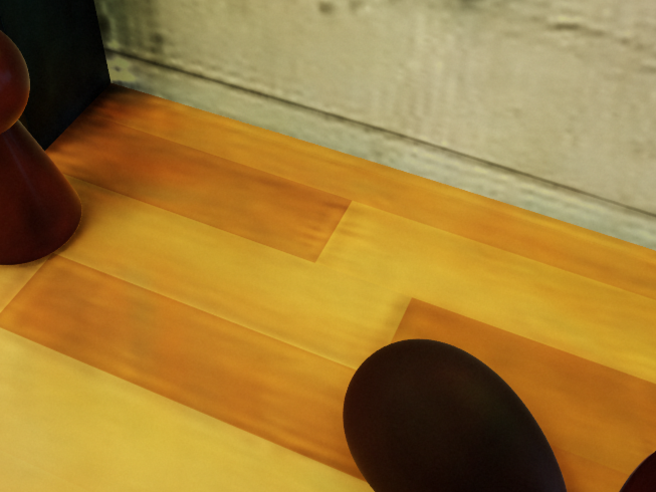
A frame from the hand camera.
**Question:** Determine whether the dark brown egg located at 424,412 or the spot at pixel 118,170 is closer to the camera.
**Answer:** the dark brown egg located at 424,412

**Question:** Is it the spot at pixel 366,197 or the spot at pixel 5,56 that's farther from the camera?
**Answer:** the spot at pixel 366,197

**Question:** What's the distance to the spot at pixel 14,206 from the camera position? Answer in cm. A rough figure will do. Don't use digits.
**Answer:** twenty-four centimetres

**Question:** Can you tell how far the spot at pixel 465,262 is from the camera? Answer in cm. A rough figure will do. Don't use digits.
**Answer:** twenty-five centimetres

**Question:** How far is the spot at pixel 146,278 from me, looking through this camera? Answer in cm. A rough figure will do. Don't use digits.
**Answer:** twenty-five centimetres

